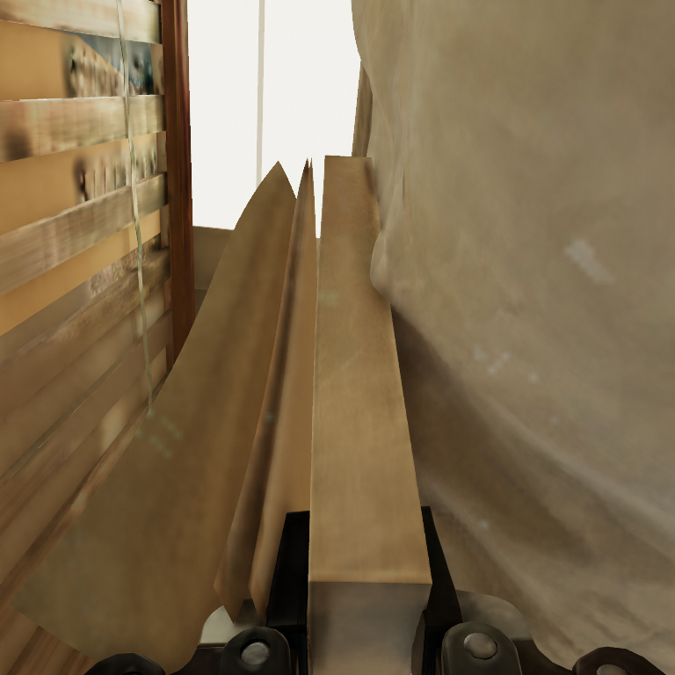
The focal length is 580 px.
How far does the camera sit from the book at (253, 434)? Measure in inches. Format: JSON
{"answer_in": 6.8}

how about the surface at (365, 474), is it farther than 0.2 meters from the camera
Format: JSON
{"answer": false}

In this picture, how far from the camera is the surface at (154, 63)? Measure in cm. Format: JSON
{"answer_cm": 114.7}

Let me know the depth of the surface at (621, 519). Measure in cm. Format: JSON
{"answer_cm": 13.0}

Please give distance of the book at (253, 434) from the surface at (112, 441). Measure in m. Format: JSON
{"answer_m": 1.061}

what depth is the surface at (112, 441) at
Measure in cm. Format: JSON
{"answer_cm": 113.3}

